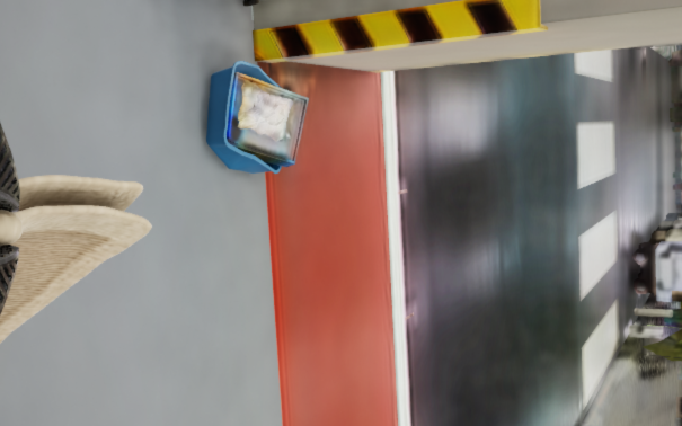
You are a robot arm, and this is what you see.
Tell me how far it is between the blue bin located at <215, 99> and the rectangular container located at <268, 152>.
(A) 0.98 m (B) 2.13 m (C) 0.45 m (D) 0.21 m
Answer:
D
How much farther away does the blue bin located at <215, 99> sit than the spot at <52, 221>?
(A) 6.77 m (B) 3.38 m (C) 1.69 m
Answer:
C
Next, the distance between the spot at <52, 221> and the spot at <93, 166>.
(A) 2.83 m (B) 0.74 m (C) 1.44 m
Answer:
C
